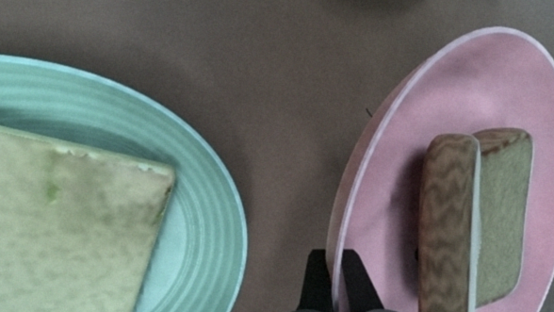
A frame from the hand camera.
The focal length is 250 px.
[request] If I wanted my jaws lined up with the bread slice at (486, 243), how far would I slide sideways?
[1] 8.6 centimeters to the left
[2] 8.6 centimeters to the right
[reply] [2] 8.6 centimeters to the right
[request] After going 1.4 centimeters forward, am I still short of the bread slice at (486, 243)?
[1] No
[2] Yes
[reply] [2] Yes
